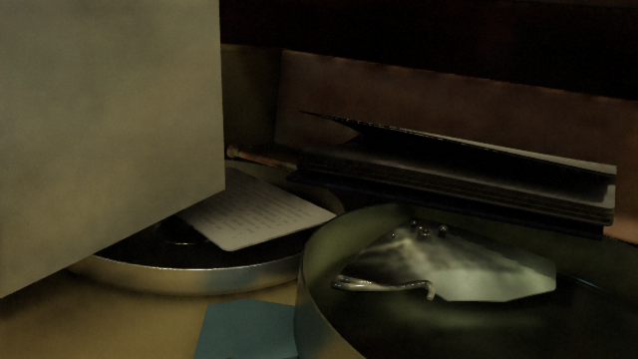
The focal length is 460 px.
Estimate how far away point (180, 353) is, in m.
0.121
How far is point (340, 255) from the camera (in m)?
0.176
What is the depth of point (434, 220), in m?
0.196
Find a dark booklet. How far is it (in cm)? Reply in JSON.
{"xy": [566, 195], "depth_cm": 15.7}
